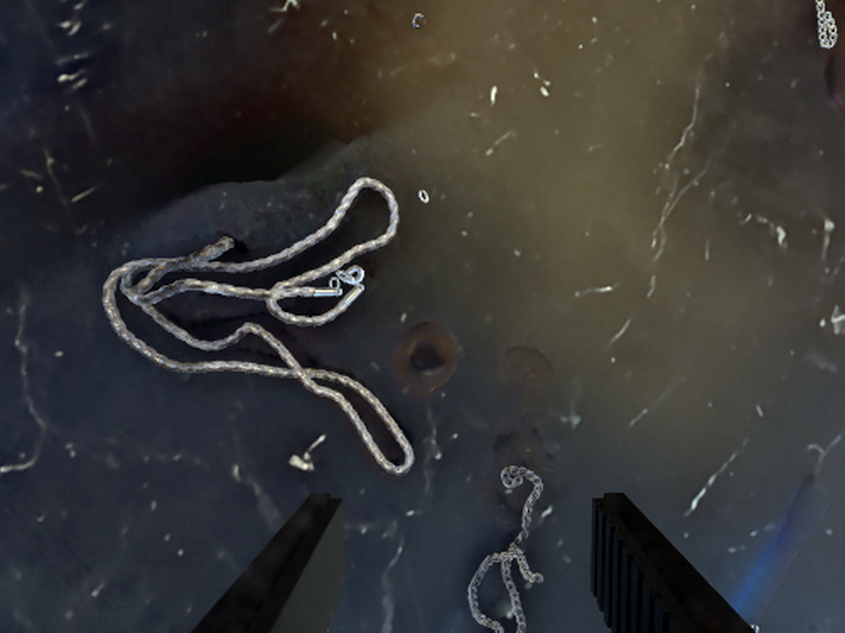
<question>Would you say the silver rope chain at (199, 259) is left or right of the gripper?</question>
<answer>Left</answer>
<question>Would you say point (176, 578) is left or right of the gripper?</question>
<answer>Left</answer>
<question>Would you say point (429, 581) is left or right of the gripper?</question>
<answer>Left</answer>
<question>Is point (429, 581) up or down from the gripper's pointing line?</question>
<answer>Down</answer>
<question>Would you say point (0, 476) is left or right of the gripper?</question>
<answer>Left</answer>
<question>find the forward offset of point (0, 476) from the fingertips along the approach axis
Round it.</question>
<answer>5 centimeters</answer>
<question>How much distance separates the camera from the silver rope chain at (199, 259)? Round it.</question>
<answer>12 centimeters</answer>
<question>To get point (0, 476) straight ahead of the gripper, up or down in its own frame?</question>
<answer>Down</answer>
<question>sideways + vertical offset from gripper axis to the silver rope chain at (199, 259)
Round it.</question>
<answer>Left by 8 centimeters / up by 6 centimeters</answer>
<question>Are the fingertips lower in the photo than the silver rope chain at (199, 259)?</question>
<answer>Yes</answer>
